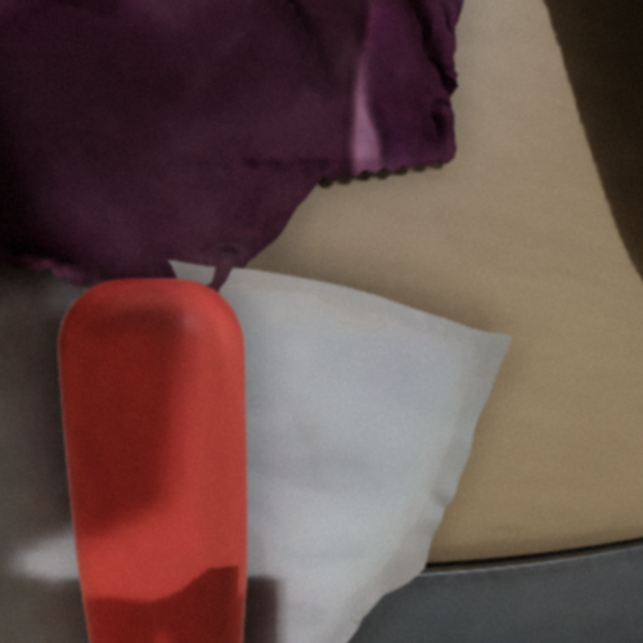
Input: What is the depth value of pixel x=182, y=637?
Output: roughly 11.1 cm
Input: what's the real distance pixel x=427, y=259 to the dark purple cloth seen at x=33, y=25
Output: roughly 9.4 cm
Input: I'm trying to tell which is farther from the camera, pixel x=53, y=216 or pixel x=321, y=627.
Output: pixel x=321, y=627
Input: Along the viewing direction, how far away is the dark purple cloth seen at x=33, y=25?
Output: roughly 7.9 cm
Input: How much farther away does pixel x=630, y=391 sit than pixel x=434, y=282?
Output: roughly 2.3 cm
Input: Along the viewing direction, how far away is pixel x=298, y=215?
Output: roughly 11.5 cm
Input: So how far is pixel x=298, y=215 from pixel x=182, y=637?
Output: roughly 9.8 cm
